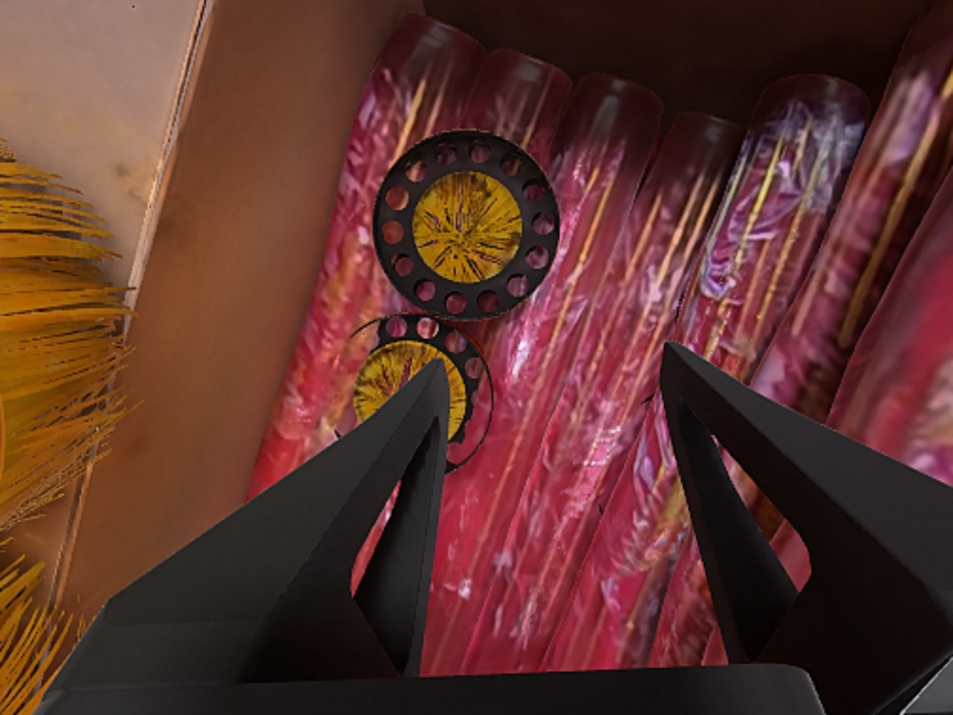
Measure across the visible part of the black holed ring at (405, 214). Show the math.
Real size ≈ 17.0 cm
Opposite edges: (466, 128), (466, 321)
Size in the image = 321 − 128 = 193 px
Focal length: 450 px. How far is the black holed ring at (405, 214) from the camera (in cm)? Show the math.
Depth = focal length × real size / size in the image = 450 × 17.0 / 193 = 39.6 cm
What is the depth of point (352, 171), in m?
0.407
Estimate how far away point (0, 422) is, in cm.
13.7
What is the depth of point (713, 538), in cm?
9.1
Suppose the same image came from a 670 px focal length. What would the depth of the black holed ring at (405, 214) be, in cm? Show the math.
Depth = focal length × real size / size in the image = 670 × 17.0 / 193 = 59.0 cm
